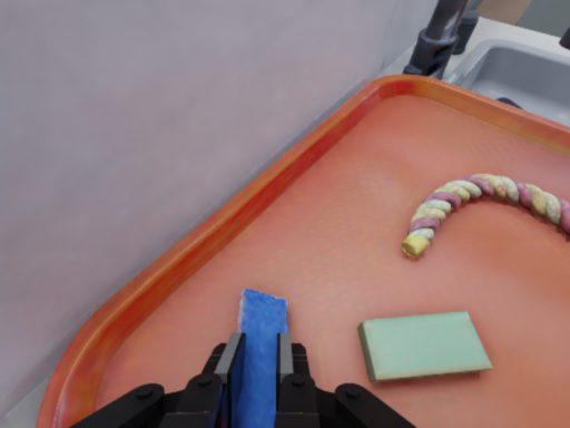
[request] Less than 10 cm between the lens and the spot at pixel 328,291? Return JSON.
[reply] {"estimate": false}
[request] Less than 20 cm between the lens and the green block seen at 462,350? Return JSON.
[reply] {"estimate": true}
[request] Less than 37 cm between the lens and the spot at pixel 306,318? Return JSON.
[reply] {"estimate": true}
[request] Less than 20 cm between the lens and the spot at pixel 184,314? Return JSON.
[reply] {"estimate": true}
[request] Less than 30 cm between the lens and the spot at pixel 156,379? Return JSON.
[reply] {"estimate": true}
